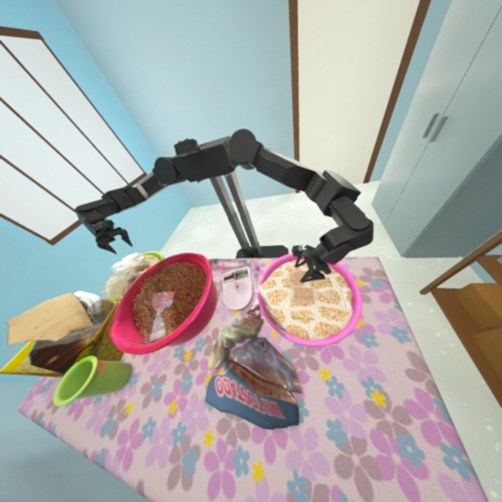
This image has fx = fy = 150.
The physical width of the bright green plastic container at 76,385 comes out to 5.2 inches.
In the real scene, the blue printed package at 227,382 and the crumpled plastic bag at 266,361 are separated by 5.2 inches, point to point.
